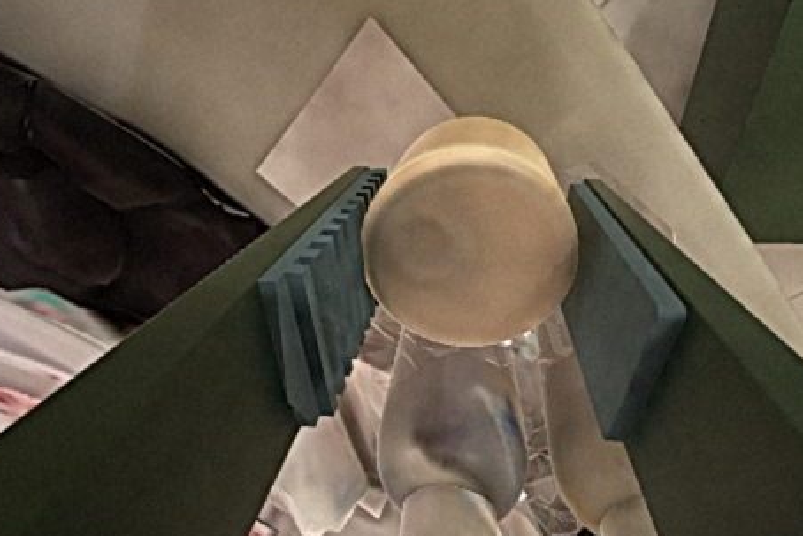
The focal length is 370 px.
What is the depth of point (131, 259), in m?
0.17
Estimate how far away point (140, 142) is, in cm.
15.6
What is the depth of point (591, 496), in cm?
11.5
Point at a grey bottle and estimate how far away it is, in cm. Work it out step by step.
Position in the image: (450, 393)
Edges: (378, 426), (527, 442)
Size in the image = sqrt((527 - 378)^2 + (442 - 426)^2) = 150 px
Real size: about 5.3 cm
Distance = focal length * real size / size in the image = 370 * 5.3 / 150 = 13.1 cm
